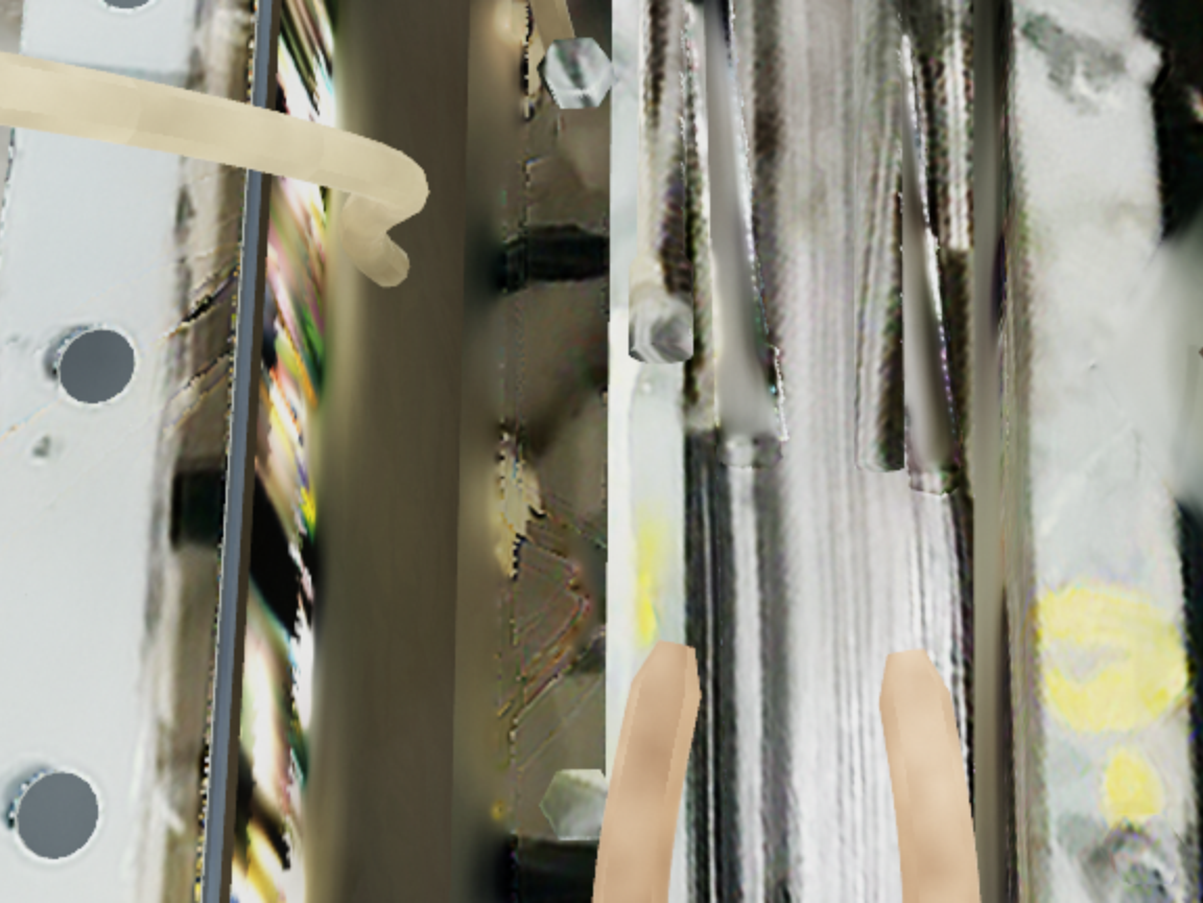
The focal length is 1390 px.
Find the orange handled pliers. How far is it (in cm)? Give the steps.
Pixel: (673, 705)
Edge pixels: (612, 768), (684, 780)
Size in pixels = sqrt((684 - 612)**2 + (780 - 768)**2) = 73 px
Actual size ~ 1.1 cm
Depth = focal length * actual size / size in pixels = 1390 * 1.1 / 73 = 20.9 cm
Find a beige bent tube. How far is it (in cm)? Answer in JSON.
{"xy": [168, 113], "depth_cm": 22.1}
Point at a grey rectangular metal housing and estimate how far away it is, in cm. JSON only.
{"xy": [145, 477], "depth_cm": 25.6}
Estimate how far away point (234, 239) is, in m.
0.27
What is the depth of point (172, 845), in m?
0.24
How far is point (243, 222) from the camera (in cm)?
26.6
